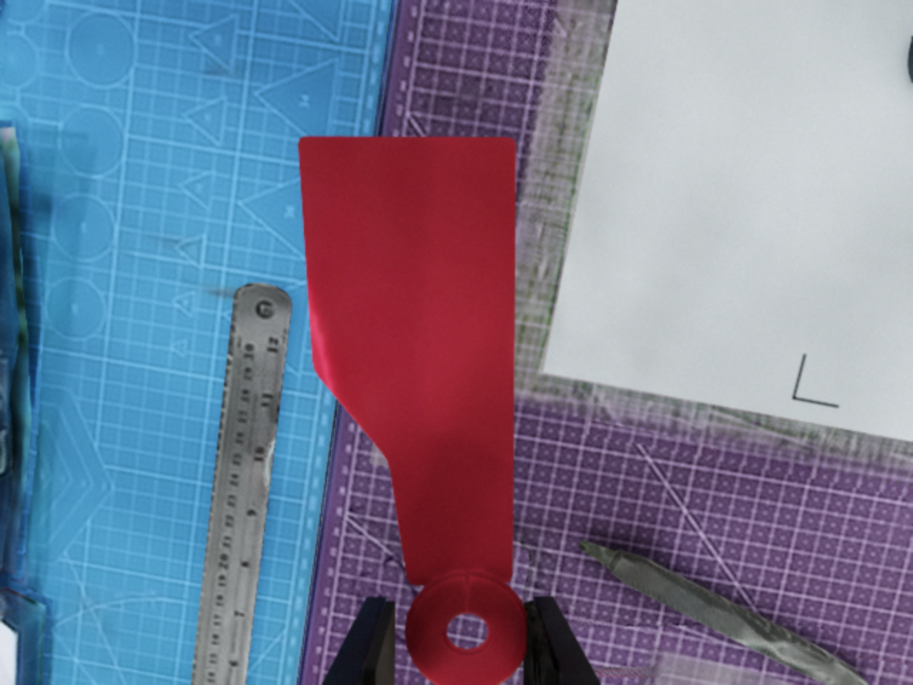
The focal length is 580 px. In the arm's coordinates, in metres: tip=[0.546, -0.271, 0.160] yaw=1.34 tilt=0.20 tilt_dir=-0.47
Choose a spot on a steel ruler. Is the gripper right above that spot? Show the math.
Steel ruler: at (243, 478)
Spot straight below the gripper: (467, 533)
Offset right in the picture ≈ -0.102 m
Offset up in the picture ≈ 0.024 m
Picture right, in the arm's axes = (cos(yaw), sin(yaw)) = (cos(1.34), sin(1.34)) = (0.229, 0.973)
Picture up, in the arm's axes = (-sin(yaw), cos(yaw)) = (-0.973, 0.229)
Move = offset right × picture right + offset up × picture up = -0.102 × (0.229, 0.973) + 0.024 × (-0.973, 0.229) = (-0.047, -0.094) m
Goal = tip + move = (0.546, -0.271) + (-0.047, -0.094) = (0.499, -0.365) m
Distance to move = √((-0.047)² + (-0.094)²) = 0.105 m
Lined up (within 0.02 m)? 0.105 ≥ 0.02, so no
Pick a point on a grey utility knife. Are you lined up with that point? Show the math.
Grey utility knife: at (763, 637)
Spot straight below the gripper: (467, 533)
Offset right in the picture ≈ 0.131 m
Offset up in the picture ≈ -0.041 m
Picture right, in the arm's axes = (cos(yaw), sin(yaw)) = (cos(1.34), sin(1.34)) = (0.229, 0.973)
Picture up, in the arm's axes = (-sin(yaw), cos(yaw)) = (-0.973, 0.229)
Move = offset right × picture right + offset up × picture up = 0.131 × (0.229, 0.973) + (-0.041) × (-0.973, 0.229) = (0.070, 0.118) m
Goal = tip + move = (0.546, -0.271) + (0.070, 0.118) = (0.616, -0.153) m
Distance to move = √(0.070² + 0.118²) = 0.137 m
Lined up (within 0.02 m)? 0.137 ≥ 0.02, so no
